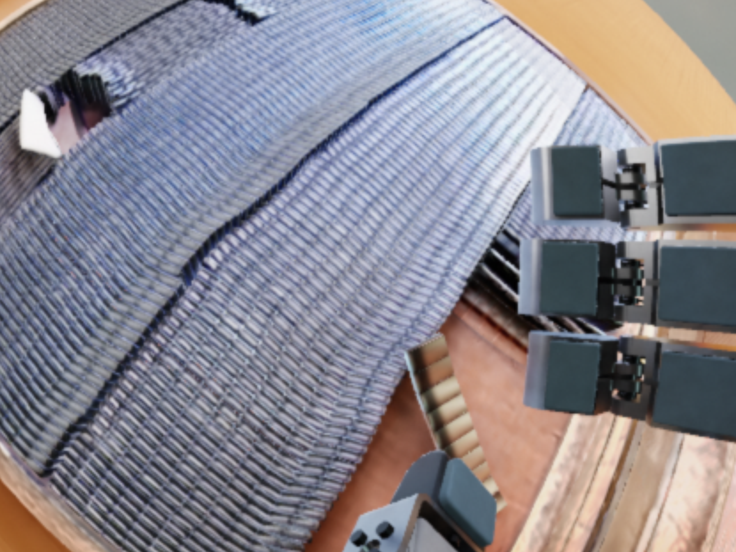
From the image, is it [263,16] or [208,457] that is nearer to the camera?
[208,457]

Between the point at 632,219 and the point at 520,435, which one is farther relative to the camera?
the point at 520,435

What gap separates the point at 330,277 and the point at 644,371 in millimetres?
111

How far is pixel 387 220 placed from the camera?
16.2 centimetres

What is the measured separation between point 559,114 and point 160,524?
0.933ft

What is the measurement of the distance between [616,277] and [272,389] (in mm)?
116

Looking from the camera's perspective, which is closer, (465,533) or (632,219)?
(465,533)

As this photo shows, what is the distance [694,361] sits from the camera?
0.086 m

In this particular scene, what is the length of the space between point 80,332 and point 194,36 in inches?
5.82

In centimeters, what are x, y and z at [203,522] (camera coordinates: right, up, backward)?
(-5.4, -7.4, -10.5)

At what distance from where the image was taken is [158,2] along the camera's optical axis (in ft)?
0.569

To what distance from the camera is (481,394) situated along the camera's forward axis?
164 mm

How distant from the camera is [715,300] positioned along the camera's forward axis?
0.083 meters

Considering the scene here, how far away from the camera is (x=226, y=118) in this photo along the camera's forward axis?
0.158 meters

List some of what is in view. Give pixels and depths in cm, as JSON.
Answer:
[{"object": "white paper slip", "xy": [32, 109], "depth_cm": 12.6}]

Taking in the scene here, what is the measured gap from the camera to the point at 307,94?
0.568ft

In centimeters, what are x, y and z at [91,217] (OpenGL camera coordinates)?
(-10.4, 2.4, -12.9)

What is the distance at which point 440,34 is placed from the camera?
0.718 feet
